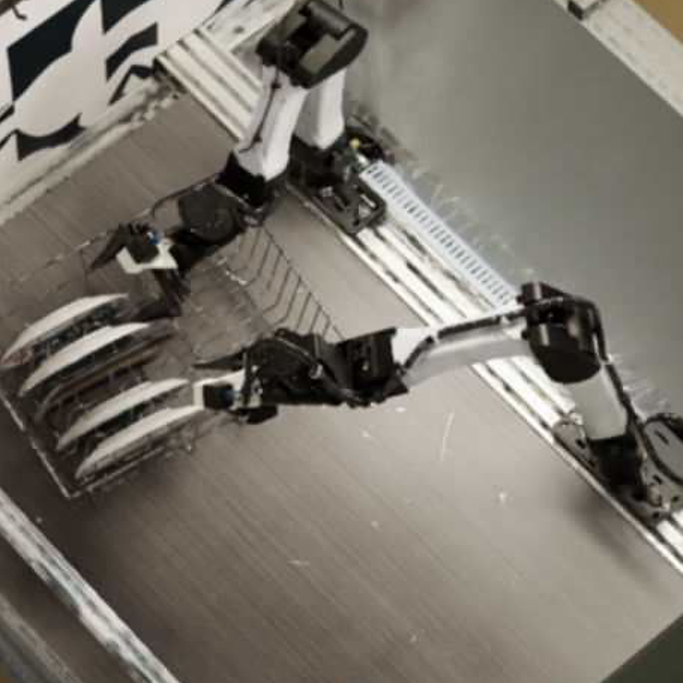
Q: Does the gap between the lens and the black rectangular plate near (159,343) exceed 21 feet?
A: no
Q: Can you tell how far pixel (150,515) is from the camera in feet? Round it. Say it as you would aloud.
A: fifteen feet
Q: What's the camera depth reading for the white plate near (146,427) in feet? Round it. Say it as you would aloud.
A: fifteen feet
